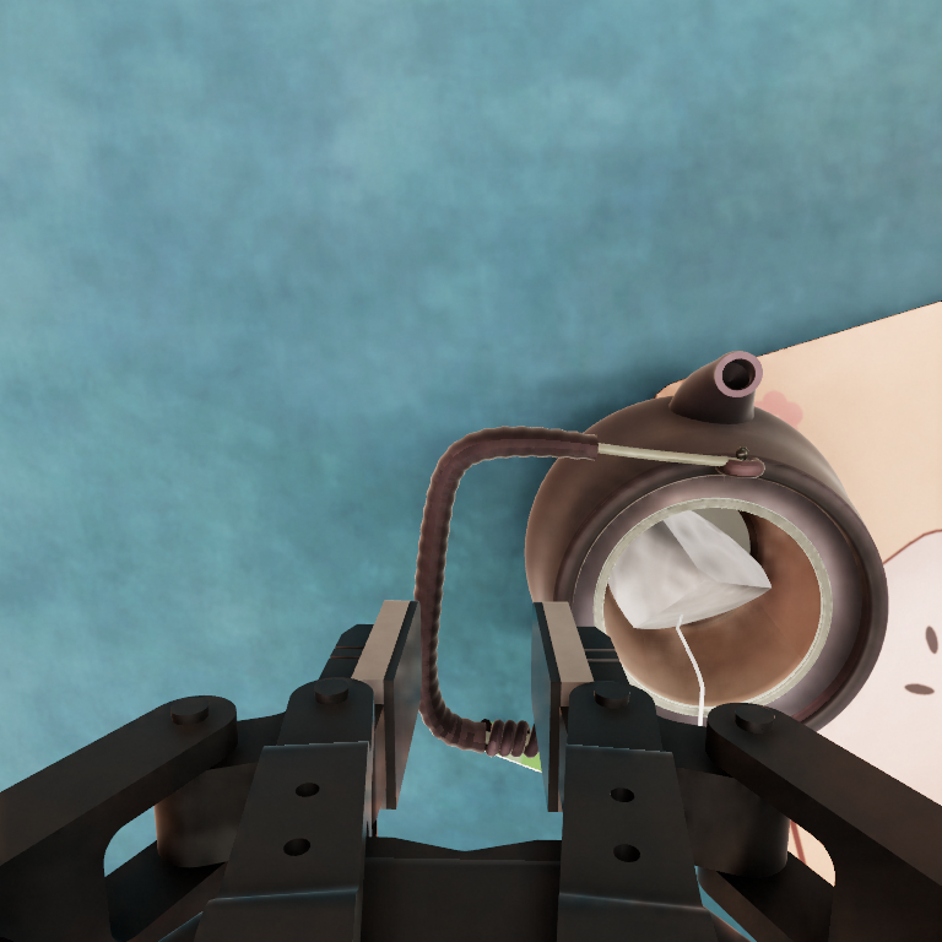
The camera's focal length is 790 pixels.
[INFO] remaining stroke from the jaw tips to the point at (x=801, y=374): 10 cm
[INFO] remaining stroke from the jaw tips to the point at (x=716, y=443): 5 cm
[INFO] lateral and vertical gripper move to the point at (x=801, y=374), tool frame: right 10 cm, up 5 cm
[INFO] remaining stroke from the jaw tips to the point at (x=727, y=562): 7 cm
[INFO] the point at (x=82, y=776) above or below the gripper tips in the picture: below
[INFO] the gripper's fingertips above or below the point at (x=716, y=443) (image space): below
